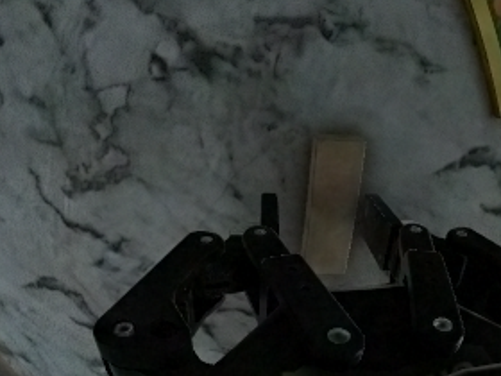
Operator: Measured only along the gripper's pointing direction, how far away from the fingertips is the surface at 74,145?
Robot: 2.0 centimetres
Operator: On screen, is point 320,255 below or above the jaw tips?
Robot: below
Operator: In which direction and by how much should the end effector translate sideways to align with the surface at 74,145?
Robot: left 13.6 centimetres
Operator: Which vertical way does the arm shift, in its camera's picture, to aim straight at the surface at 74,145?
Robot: up
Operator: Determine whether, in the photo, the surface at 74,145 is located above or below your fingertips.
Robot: above
